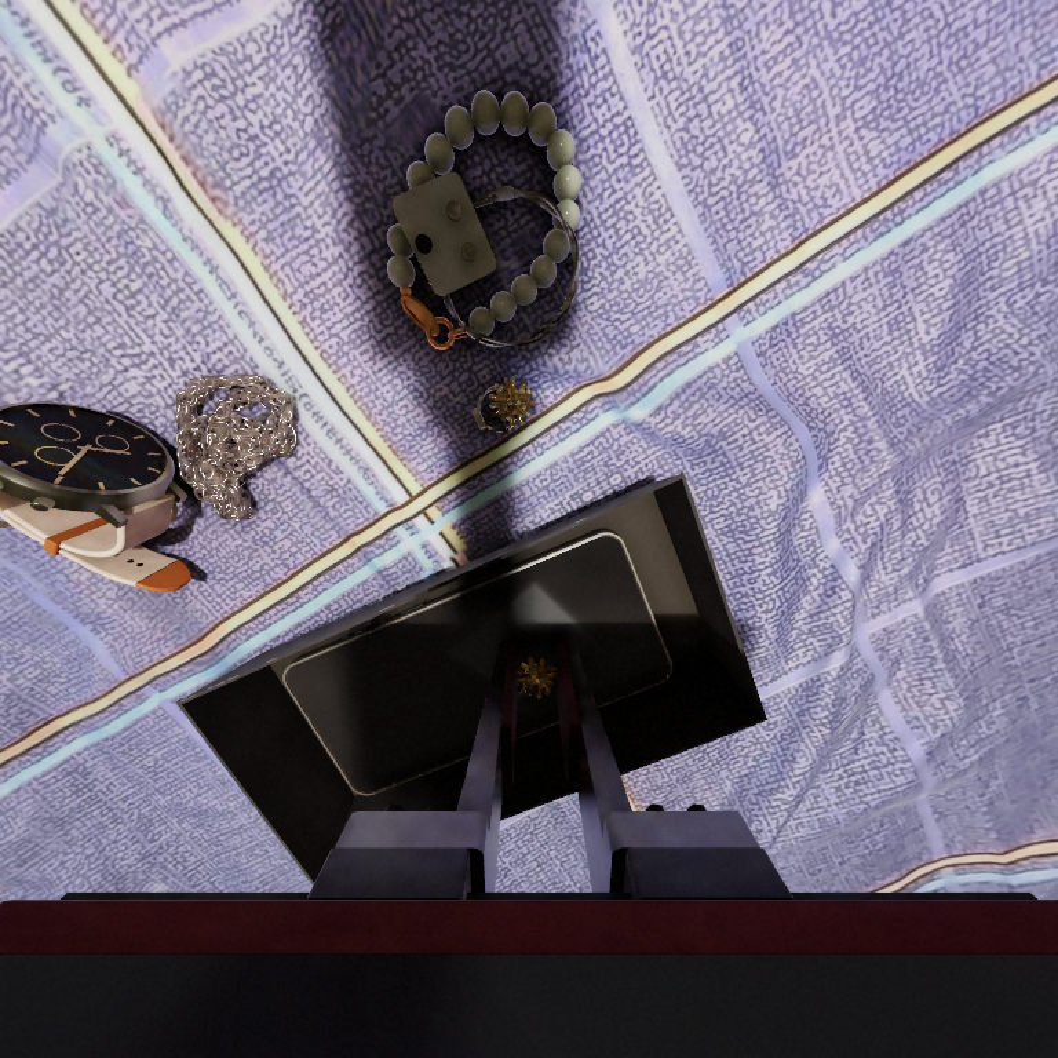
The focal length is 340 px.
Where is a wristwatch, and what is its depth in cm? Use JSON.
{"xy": [109, 482], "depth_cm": 11.8}
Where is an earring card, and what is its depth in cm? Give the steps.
Pixel: (441, 237)
Opposite edges: (413, 250), (477, 217)
Apparent size = sqrt((477 - 413)^2 + (250 - 217)^2) = 72 px
Physical size ≈ 2.5 cm
Distance = focal length * physical size / apparent size = 340 * 2.5 / 72 = 11.8 cm
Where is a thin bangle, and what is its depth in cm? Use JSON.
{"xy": [499, 193], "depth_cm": 11.8}
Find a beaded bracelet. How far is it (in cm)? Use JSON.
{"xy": [566, 179], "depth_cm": 11.4}
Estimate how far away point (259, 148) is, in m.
0.12
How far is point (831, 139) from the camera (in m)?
0.12
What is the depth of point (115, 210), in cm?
11.8
